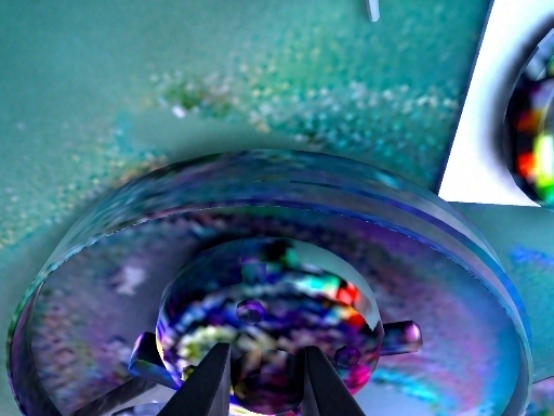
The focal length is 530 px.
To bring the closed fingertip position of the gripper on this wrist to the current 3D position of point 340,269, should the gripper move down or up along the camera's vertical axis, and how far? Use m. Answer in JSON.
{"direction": "up", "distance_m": 0.022}

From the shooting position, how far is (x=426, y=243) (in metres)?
0.110

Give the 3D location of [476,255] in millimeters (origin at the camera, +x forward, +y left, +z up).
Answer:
(119, -45, -11)

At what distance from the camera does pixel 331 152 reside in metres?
0.122

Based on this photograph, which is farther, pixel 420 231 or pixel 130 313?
pixel 130 313

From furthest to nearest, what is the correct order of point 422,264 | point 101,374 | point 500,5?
1. point 101,374
2. point 422,264
3. point 500,5

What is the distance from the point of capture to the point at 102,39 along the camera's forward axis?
0.351ft

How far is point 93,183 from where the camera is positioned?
0.419 ft

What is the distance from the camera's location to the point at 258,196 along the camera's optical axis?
0.106 meters

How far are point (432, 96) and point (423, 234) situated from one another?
0.098 ft

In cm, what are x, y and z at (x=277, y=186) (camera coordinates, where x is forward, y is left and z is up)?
(10.8, 0.0, 0.4)

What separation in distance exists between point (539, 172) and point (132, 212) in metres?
0.086

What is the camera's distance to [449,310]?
13.0cm

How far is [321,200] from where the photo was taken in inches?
4.18

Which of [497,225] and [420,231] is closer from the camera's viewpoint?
[420,231]

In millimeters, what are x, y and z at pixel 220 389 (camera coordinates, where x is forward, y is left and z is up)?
(92, 10, -31)

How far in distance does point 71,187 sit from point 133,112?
0.027 metres

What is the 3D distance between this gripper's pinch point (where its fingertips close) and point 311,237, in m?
0.029

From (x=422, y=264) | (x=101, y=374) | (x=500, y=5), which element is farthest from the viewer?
(x=101, y=374)

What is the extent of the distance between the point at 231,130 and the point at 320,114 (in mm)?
20

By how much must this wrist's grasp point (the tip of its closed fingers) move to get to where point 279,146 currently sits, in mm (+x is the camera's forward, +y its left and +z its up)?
(7, -3, 48)

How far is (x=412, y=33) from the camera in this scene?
10.6 cm

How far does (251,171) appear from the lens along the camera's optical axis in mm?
113

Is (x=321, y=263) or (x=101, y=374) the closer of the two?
(x=321, y=263)

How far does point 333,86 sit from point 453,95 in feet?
0.085

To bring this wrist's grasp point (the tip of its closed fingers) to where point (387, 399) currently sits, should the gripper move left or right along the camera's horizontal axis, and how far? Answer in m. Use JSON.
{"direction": "right", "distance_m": 0.034}

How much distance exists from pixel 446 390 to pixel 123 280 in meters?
0.093
